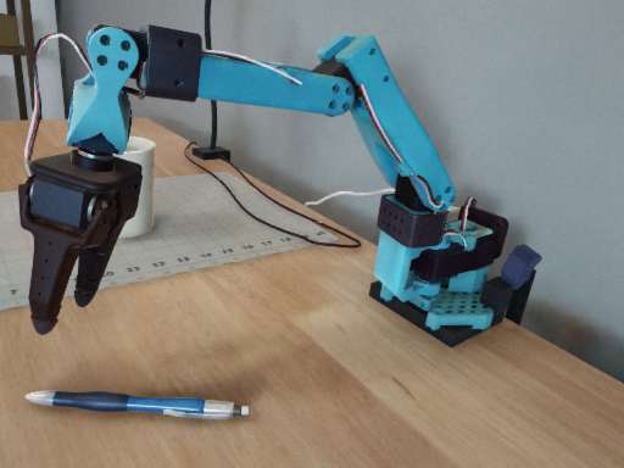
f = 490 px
The camera is separated from the grey cutting mat at column 204, row 239 by 56 centimetres.
Looking at the surface at column 20, row 162 and the blue pen at column 160, row 406, what sits nearer the lens is the blue pen at column 160, row 406.
Of the surface at column 544, row 90 and the surface at column 456, row 323, the more distant from the viewpoint is the surface at column 544, row 90.
From the camera's viewpoint, the farther of the surface at column 98, row 274 and the surface at column 433, row 356 is the surface at column 433, row 356.
